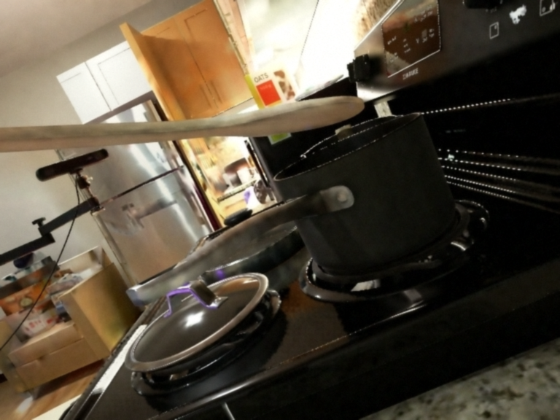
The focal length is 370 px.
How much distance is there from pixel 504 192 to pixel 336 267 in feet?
0.723

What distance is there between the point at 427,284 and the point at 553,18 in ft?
0.781

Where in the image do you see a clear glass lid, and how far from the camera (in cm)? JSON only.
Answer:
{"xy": [193, 324], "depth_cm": 38.4}

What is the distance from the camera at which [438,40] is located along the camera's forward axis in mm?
493

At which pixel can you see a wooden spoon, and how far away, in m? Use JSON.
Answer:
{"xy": [318, 111], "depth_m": 0.244}

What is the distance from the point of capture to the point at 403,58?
2.045 ft

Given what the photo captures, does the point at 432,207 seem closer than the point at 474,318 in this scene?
No

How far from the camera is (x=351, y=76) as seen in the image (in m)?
0.894

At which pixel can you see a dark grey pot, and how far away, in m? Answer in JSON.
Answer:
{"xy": [329, 189], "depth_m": 0.346}

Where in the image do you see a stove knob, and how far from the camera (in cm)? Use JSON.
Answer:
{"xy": [363, 67], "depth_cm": 82.5}

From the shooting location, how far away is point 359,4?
3.268 ft

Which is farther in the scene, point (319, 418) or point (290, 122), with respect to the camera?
point (319, 418)

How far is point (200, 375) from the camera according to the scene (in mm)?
341

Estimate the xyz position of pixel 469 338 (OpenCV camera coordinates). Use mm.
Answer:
(143, 97, 281)

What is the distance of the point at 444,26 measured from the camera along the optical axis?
47.4 centimetres

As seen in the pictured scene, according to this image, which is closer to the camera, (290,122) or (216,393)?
(290,122)

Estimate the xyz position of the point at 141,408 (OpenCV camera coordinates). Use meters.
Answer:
(-0.126, 0.181, 0.341)

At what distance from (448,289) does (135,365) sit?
30.0cm

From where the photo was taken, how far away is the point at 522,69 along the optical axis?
447mm

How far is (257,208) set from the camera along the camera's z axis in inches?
58.32

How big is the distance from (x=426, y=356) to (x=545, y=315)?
0.093 metres
